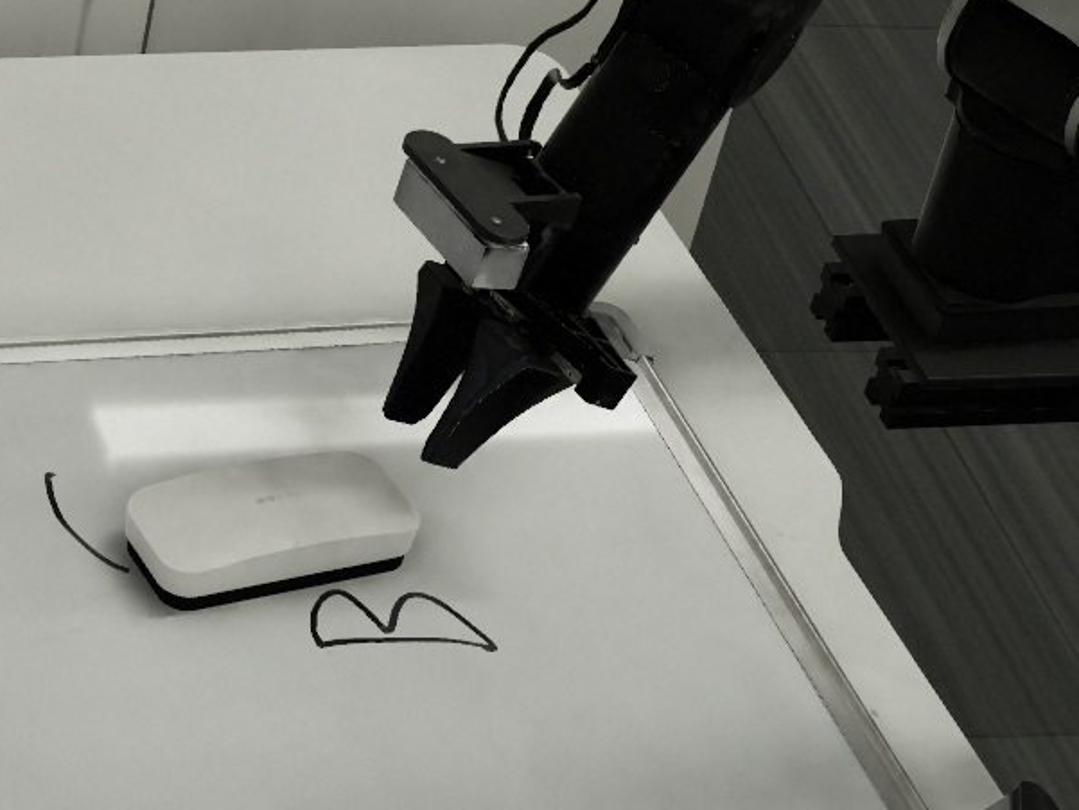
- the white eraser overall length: 0.13 meters
